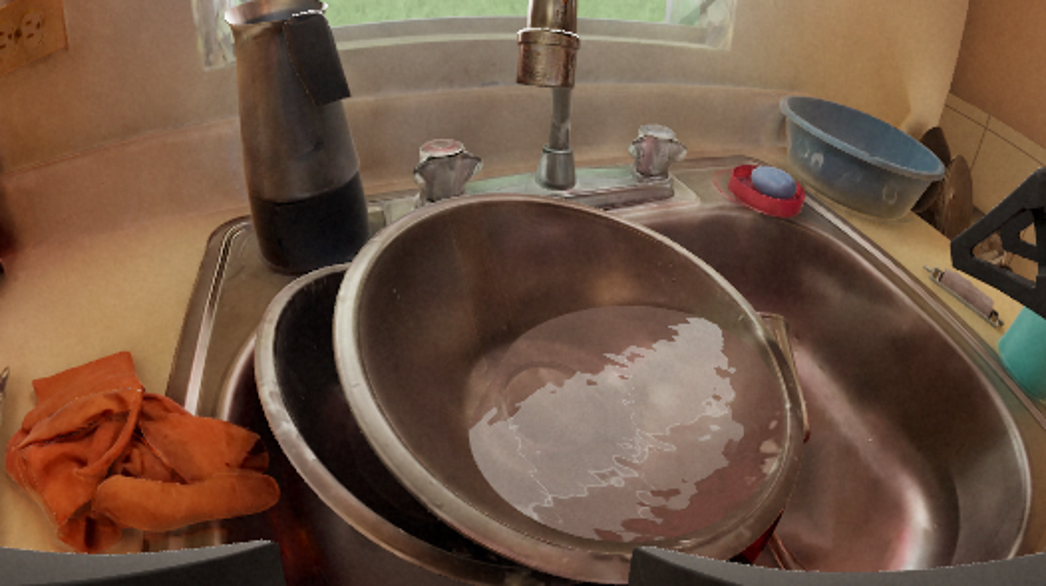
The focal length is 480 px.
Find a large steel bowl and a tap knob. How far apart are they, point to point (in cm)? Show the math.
Large steel bowl: at (541, 330), depth ≈ 34.7 cm
Tap knob: at (436, 157), depth ≈ 37.1 cm
Difference in the image plane ≈ 15.4 cm
Depth difference = 37.1 − 34.7 = 2.4 cm
Straight-line distance = √(difference in the image plane² + depth difference²) = √(15.4² + 2.4²) = 15.6 cm
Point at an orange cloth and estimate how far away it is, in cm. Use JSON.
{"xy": [66, 455], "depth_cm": 16.7}
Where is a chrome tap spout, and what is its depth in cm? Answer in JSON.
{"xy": [549, 28], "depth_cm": 16.3}
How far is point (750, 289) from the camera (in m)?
0.479
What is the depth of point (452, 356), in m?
0.310
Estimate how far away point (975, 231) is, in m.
0.148
